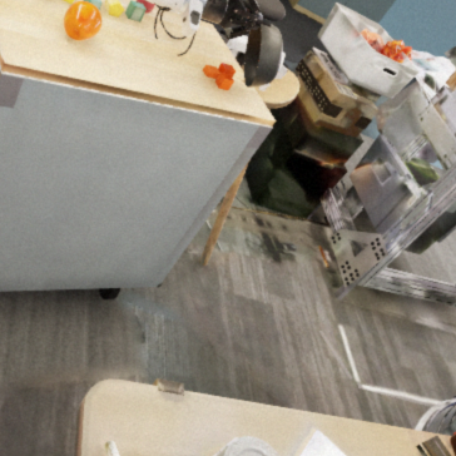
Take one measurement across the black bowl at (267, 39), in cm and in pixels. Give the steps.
True span ≈ 14.3 cm
Edges: (263, 25), (263, 85)
Span in the image = 85 − 25 = 60 px
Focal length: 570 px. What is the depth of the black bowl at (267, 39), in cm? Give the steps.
Depth = focal length × true span ÷ span in the image = 570 × 14.3 ÷ 60 = 135.8 cm
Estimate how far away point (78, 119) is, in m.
1.24
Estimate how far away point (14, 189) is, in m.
1.33
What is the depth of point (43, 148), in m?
1.27
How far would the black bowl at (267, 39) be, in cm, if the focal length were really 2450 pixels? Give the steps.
Depth = focal length × true span ÷ span in the image = 2450 × 14.3 ÷ 60 = 583.9 cm
